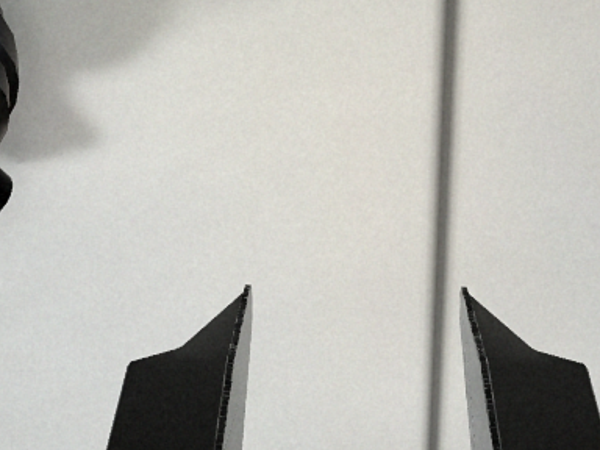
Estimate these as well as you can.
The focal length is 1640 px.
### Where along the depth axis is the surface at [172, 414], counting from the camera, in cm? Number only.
17.3

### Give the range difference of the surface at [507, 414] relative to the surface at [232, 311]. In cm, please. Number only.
-3.2

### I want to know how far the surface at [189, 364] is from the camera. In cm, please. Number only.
18.3

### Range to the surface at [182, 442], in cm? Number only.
16.8

